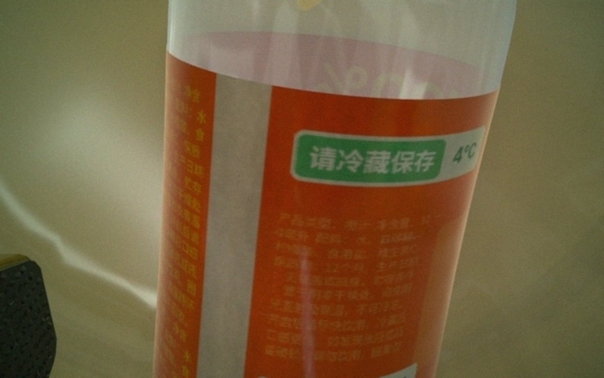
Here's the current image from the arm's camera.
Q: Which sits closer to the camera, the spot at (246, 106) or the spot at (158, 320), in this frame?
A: The spot at (246, 106)
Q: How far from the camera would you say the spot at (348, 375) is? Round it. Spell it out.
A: Ten centimetres
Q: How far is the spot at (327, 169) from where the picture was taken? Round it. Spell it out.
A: Eight centimetres
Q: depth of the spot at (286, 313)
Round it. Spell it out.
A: Nine centimetres
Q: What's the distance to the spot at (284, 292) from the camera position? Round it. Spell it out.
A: Nine centimetres
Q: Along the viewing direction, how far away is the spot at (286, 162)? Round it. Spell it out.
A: Nine centimetres
